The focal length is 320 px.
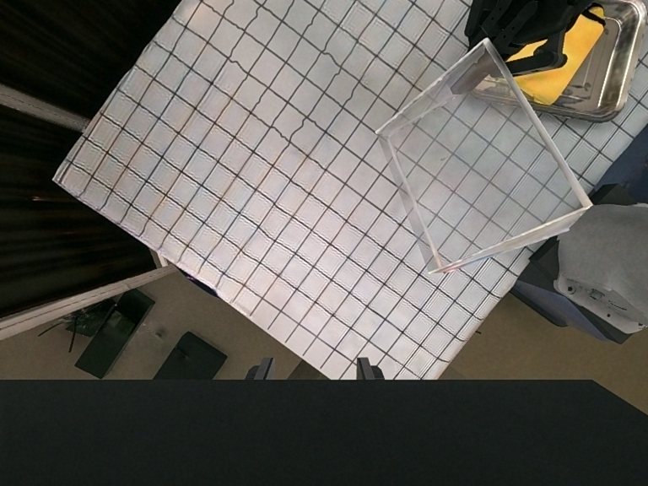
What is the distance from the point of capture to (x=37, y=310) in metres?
0.609

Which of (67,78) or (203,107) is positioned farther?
(67,78)

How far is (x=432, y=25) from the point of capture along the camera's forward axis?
1.619 ft

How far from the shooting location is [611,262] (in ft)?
1.395

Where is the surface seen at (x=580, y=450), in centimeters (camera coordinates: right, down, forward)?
(2.7, 2.2, 3.3)

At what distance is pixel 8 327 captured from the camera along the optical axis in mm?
549

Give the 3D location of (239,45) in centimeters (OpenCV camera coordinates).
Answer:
(-13.4, -31.2, 49.7)

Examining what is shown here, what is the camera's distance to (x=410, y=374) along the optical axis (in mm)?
552

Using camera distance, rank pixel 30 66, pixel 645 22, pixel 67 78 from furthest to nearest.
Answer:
pixel 67 78, pixel 30 66, pixel 645 22

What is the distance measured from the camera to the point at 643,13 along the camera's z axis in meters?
0.470

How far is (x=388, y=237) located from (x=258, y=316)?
0.260 meters

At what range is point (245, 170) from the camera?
0.517 m

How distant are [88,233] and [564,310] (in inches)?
52.55

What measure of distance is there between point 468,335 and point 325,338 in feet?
0.814

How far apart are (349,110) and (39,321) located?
2.290ft

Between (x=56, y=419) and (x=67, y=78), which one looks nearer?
(x=56, y=419)

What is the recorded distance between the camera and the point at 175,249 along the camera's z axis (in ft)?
1.740
